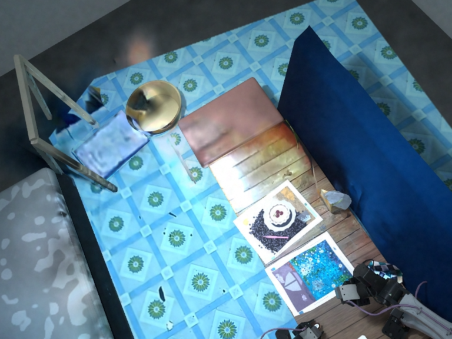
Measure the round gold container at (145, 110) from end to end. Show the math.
True span ≈ 36.4 cm
Endpoints: (153, 80), (153, 137)
Apparent span = 137 - 80 = 57 px
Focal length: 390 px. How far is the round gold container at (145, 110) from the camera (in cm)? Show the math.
Depth = focal length * true span / apparent span = 390 * 36.4 / 57 = 249.1 cm
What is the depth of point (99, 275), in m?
2.096
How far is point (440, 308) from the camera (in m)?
1.516
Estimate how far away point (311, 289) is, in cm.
172.3
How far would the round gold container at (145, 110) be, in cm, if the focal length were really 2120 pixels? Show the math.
Depth = focal length * true span / apparent span = 2120 * 36.4 / 57 = 1353.8 cm
